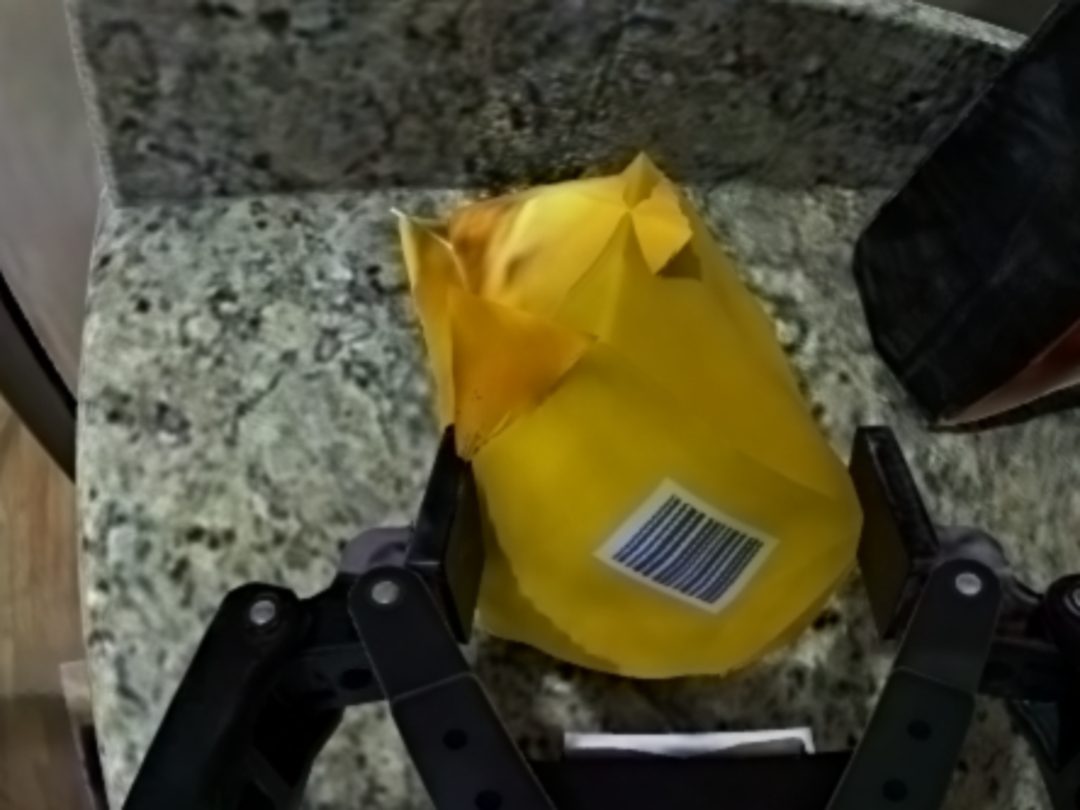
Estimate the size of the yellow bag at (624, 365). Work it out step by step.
True span: about 10.6 cm
Edges: (581, 180), (696, 673)
Span in pixels = sqrt((696 - 581)^2 + (673 - 180)^2) = 506 px
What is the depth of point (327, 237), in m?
0.249
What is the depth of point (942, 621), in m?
0.092
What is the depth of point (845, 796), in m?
0.066
